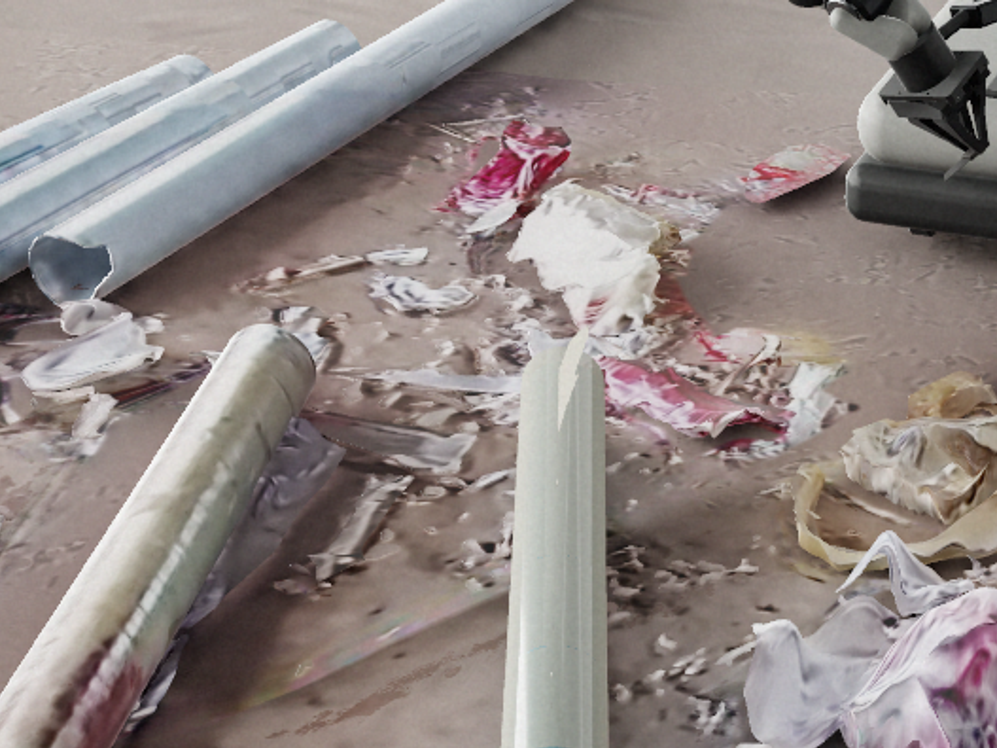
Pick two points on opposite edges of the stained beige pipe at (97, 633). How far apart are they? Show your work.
Actual span ≈ 9.4 cm
Opposite edges: (55, 609), (156, 667)
Span in pixels = √((156 - 55)² + (667 - 609)²) = 116 px
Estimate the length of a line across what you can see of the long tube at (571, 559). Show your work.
Actual span ≈ 7.9 cm
Opposite edges: (512, 559), (605, 559)
Span in pixels = 605 - 512 = 93 px
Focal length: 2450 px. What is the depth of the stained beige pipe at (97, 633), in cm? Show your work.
Distance = focal length × actual span / span in pixels = 2450 × 9.4 / 116 = 198.5 cm
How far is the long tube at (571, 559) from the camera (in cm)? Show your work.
Distance = focal length × actual span / span in pixels = 2450 × 7.9 / 93 = 208.1 cm
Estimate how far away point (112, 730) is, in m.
1.93
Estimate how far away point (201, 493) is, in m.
2.16
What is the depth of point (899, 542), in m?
2.18
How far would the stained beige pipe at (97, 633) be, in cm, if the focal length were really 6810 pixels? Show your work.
Distance = focal length × actual span / span in pixels = 6810 × 9.4 / 116 = 551.8 cm
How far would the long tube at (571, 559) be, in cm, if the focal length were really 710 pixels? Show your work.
Distance = focal length × actual span / span in pixels = 710 × 7.9 / 93 = 60.3 cm
